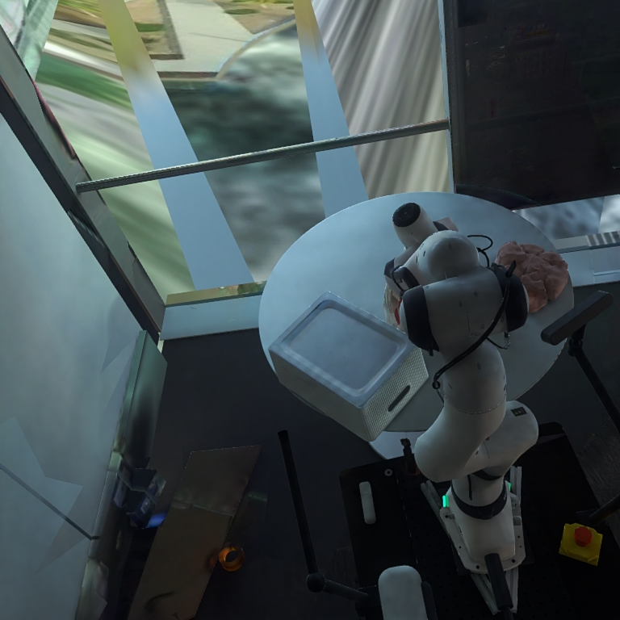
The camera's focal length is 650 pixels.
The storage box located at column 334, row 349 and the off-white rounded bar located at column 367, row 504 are 42 centimeters apart.
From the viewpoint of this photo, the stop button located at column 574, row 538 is 143 centimeters away.
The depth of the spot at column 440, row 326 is 108 centimeters.
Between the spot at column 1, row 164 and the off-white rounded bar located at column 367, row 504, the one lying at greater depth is the spot at column 1, row 164.
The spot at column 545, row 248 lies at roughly 210 centimeters from the camera.
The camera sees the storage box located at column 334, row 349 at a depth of 181 centimeters.
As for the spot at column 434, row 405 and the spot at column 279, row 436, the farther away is the spot at column 434, row 405.
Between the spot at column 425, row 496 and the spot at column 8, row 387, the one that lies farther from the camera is the spot at column 8, row 387.
